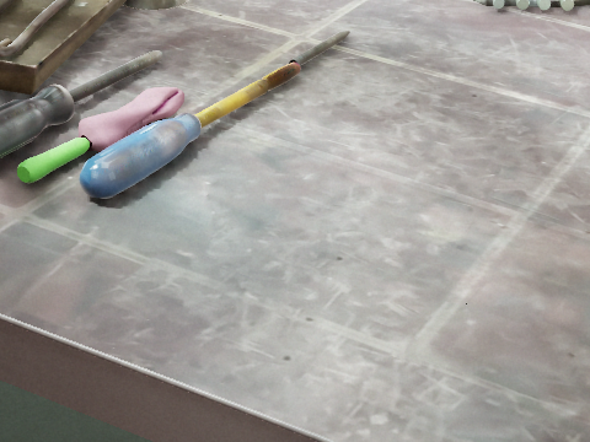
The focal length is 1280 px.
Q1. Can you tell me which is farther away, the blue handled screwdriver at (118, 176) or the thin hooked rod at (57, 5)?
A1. the thin hooked rod

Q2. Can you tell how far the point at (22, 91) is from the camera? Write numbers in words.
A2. seven hundred seventy-three millimetres

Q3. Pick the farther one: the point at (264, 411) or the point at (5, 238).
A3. the point at (5, 238)

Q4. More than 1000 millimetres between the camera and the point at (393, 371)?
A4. no

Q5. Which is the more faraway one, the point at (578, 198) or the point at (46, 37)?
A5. the point at (46, 37)

